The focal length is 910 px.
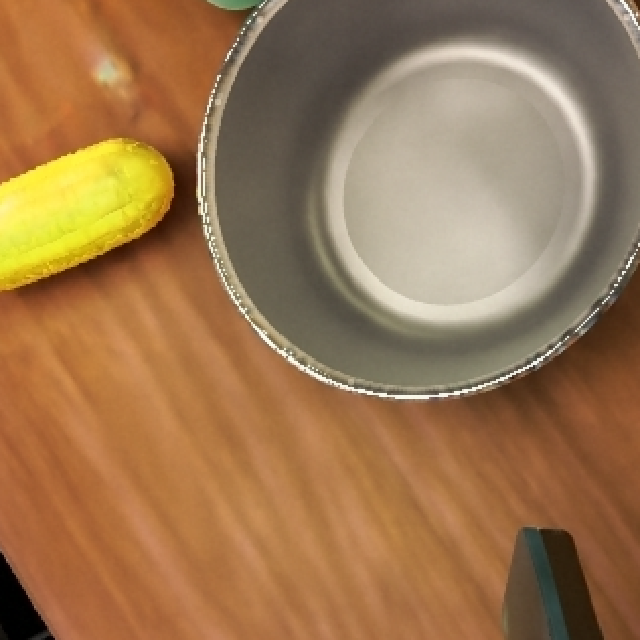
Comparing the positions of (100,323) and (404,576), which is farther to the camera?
(100,323)

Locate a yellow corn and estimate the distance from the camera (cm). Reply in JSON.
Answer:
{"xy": [63, 219], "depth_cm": 28.8}

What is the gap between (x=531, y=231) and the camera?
27.0cm

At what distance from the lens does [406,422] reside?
28.2 cm

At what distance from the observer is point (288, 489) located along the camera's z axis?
294mm

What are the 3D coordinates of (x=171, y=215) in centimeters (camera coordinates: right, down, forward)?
(-5.0, -3.4, 31.1)

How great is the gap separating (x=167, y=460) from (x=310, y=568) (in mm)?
62

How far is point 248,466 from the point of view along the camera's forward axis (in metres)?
0.299

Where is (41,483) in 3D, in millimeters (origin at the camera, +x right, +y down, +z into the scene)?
(-102, 60, 325)

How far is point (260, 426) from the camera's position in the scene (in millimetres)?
298

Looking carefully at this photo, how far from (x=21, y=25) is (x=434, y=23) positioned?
150 millimetres

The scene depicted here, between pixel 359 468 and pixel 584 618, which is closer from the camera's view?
pixel 584 618

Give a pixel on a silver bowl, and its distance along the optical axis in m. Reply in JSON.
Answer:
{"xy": [487, 88], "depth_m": 0.276}

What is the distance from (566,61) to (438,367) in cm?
9.1

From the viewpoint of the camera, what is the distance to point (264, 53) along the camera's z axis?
0.258 metres

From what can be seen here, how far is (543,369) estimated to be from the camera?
0.269 m

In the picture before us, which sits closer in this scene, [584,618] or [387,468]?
[584,618]

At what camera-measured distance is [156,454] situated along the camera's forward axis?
0.310 meters

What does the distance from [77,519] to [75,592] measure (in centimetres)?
2.7
